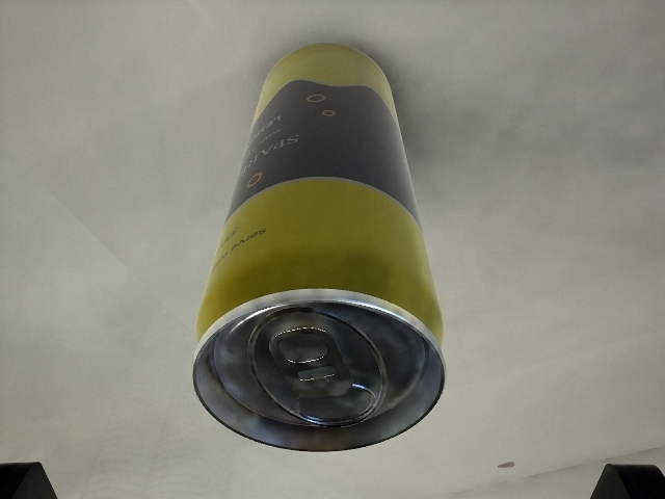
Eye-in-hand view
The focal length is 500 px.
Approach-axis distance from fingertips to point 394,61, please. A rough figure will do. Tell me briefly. Roughly 16 cm.
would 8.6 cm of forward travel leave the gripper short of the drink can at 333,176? No
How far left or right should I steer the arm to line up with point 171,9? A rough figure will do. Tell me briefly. About 6 cm left, I think.
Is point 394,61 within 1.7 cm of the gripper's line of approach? No
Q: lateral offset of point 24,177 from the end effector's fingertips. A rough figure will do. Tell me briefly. Just about 15 cm left.
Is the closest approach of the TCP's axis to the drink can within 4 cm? Yes
